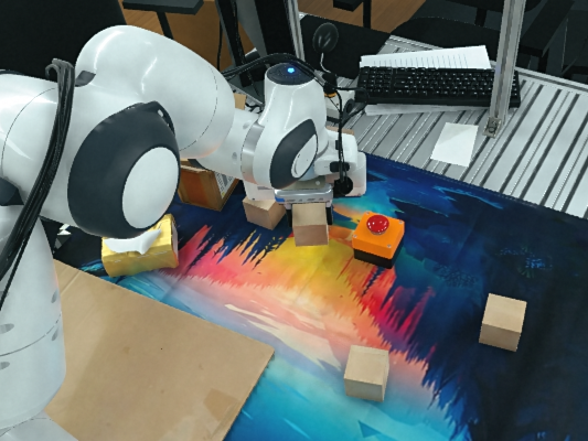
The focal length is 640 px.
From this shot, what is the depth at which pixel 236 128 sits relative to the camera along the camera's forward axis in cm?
87.6

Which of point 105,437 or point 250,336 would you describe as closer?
point 105,437

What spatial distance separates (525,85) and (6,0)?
4.434ft

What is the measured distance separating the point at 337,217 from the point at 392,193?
12.3cm

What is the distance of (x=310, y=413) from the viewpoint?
99.2 cm

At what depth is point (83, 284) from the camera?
1.207 metres

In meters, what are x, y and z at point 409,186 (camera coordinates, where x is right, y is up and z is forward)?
(0.231, 0.067, 1.278)

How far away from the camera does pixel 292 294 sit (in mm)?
1142

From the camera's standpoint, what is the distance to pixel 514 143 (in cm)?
132.2

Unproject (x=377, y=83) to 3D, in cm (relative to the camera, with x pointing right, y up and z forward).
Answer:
(18.9, 31.0, 145.1)

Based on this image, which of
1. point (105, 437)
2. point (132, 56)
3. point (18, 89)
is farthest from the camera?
point (105, 437)

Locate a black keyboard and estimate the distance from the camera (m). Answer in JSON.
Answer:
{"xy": [466, 85], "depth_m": 1.411}

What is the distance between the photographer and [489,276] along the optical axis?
3.663ft

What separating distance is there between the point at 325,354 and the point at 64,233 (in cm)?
60.4

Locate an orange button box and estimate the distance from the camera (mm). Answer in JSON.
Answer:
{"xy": [378, 232], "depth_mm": 1113}

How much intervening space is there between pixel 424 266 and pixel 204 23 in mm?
1721

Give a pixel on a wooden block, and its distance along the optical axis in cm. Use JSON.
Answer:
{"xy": [363, 376], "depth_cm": 95.8}

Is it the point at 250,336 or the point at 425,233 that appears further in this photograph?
the point at 425,233

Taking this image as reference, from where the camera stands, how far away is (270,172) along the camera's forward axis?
861 mm

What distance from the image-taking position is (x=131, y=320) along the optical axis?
44.97 inches
